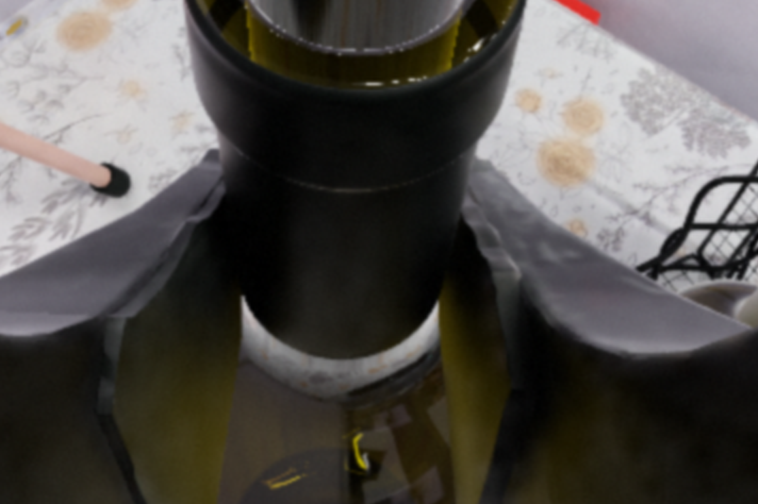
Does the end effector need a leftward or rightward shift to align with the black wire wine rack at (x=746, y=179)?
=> right
